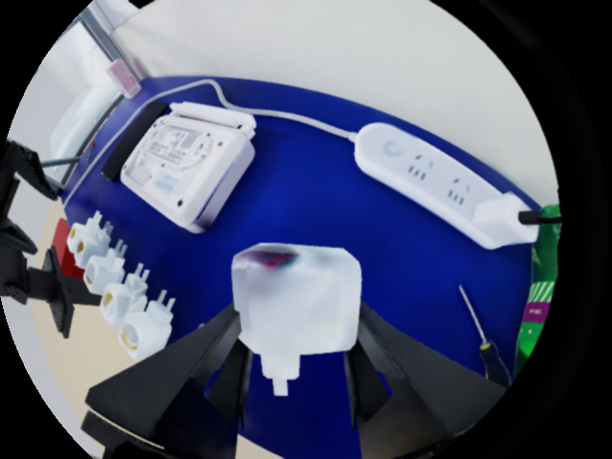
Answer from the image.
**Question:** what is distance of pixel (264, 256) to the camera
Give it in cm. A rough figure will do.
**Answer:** 7cm

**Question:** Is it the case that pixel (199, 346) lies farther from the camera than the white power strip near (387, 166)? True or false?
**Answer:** False

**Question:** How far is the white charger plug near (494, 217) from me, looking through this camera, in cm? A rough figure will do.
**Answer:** 12cm

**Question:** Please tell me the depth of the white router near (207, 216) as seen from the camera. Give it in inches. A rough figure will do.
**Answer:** 8in

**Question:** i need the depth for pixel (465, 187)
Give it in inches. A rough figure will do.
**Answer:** 6in

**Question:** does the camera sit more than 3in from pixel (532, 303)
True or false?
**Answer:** True

